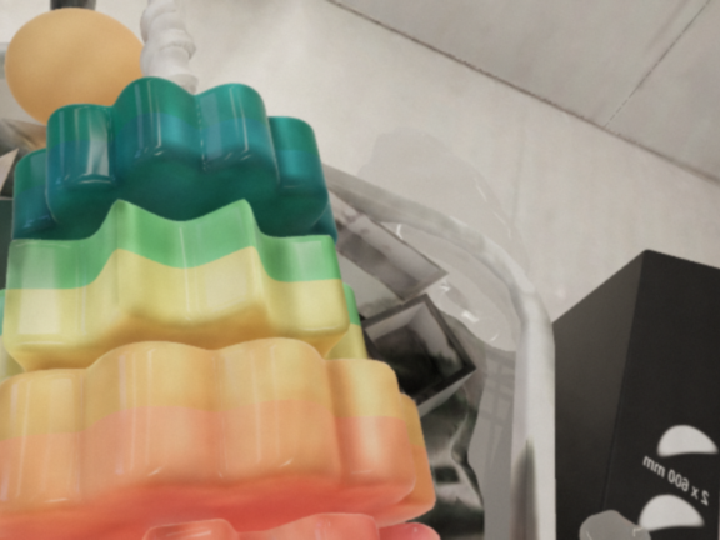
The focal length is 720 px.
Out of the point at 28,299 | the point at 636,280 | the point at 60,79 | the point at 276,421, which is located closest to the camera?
the point at 276,421

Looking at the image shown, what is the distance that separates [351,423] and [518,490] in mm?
146

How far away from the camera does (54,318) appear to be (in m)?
0.167

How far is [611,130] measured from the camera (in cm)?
103.9

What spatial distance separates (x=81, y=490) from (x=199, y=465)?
0.024 m

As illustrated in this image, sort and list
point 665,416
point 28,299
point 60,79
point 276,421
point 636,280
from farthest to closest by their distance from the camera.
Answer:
point 636,280 > point 665,416 > point 60,79 > point 28,299 > point 276,421

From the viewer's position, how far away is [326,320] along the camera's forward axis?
185mm

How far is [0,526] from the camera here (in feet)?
0.467

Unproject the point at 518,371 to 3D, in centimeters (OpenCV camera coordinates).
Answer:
(7.0, 4.5, 32.6)

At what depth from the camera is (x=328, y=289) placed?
19.0 cm

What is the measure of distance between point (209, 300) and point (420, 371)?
0.493 feet

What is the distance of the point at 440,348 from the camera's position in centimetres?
30.0

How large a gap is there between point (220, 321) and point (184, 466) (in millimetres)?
41

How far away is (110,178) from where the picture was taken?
188 millimetres

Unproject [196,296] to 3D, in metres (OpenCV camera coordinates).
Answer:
(-0.039, 0.006, 0.170)

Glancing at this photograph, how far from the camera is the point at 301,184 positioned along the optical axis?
208 millimetres

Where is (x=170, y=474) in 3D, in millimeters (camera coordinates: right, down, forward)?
(-36, 39, 134)

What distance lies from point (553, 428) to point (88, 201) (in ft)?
0.680

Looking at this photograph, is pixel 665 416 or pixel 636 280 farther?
pixel 636 280

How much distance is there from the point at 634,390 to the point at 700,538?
6.7 cm

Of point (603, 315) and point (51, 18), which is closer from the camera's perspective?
point (51, 18)

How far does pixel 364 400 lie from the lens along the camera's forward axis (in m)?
0.166

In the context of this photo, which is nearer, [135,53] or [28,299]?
[28,299]
